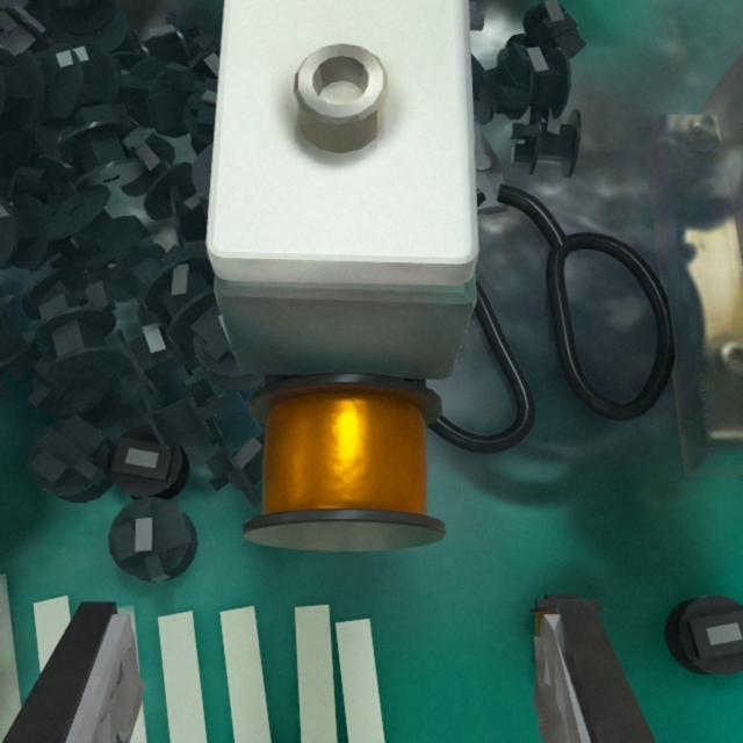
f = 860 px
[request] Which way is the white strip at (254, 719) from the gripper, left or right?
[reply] left
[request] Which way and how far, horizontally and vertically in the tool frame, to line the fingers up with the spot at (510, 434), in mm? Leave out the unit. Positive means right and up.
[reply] [62, -95]
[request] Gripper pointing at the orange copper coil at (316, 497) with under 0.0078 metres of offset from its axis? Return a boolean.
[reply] false
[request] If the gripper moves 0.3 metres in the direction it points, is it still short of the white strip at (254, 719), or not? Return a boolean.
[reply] false
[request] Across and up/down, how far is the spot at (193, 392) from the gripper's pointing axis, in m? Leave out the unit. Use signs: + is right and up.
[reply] [-0.067, -0.074]
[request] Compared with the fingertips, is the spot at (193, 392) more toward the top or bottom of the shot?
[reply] top
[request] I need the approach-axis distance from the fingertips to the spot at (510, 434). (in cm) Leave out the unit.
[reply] 22.4
